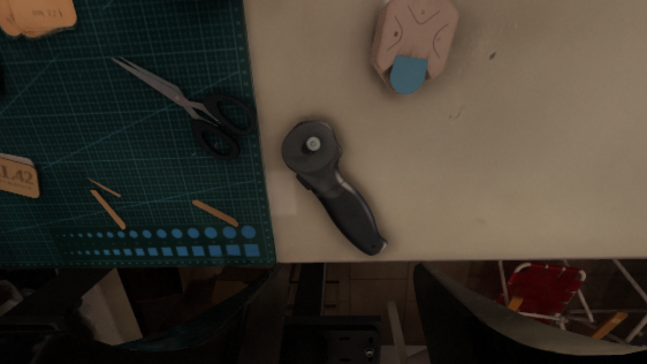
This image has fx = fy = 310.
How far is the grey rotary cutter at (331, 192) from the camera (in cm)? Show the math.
Physical size ≈ 15.0 cm
Edges: (298, 124), (358, 248)
Apparent size = √((358 − 298)² + (248 − 124)²) = 138 px
Depth = focal length × physical size ÷ apparent size = 310 × 15.0 ÷ 138 = 33.7 cm
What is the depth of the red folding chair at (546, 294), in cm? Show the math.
Physical size ≈ 35.8 cm
Edges: (498, 296), (582, 294)
Apparent size = √((582 − 498)² + (296 − 294)²) = 84 px
Depth = focal length × physical size ÷ apparent size = 310 × 35.8 ÷ 84 = 132.1 cm
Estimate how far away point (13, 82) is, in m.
0.313
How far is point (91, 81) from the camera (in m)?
0.309
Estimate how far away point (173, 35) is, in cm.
28.8
